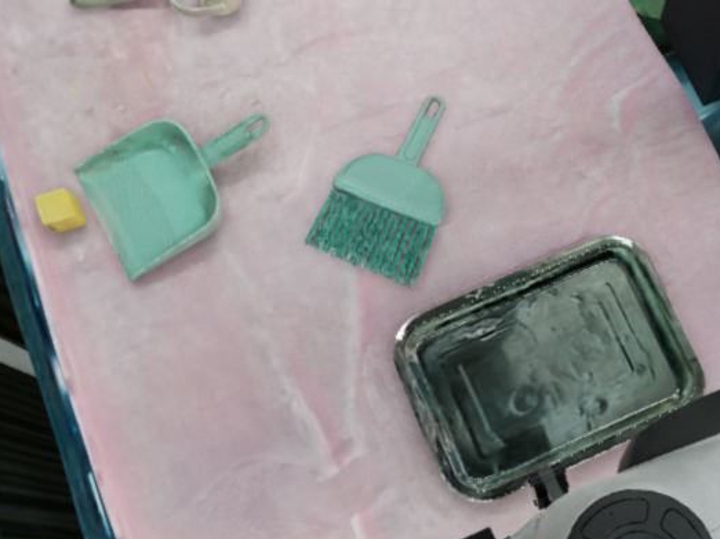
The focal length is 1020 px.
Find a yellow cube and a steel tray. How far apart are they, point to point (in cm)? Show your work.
Yellow cube: at (62, 214), depth ≈ 103.5 cm
Steel tray: at (480, 365), depth ≈ 97.6 cm
Difference in the image plane ≈ 44.4 cm
Depth difference = 103.5 - 97.6 = 5.9 cm
Straight-line distance = √(difference in the image plane² + depth difference²) = √(44.4² + 5.9²) = 44.8 cm
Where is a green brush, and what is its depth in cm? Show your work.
Position in the image: (388, 174)
Opposite edges: (358, 266), (434, 95)
Size in the image = √((434 - 358)² + (266 - 95)²) = 187 px
Real size ≈ 19.8 cm
Distance = focal length · real size / size in the image = 1020 · 19.8 / 187 = 108.0 cm
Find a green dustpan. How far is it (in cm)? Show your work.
Position in the image: (135, 212)
Opposite edges: (100, 224), (270, 123)
Size in the image = √((270 - 100)² + (224 - 123)²) = 198 px
Real size ≈ 20.8 cm
Distance = focal length · real size / size in the image = 1020 · 20.8 / 198 = 107.2 cm
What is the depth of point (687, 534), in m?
0.46
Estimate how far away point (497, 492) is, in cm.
92.5
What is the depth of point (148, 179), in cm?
106.7
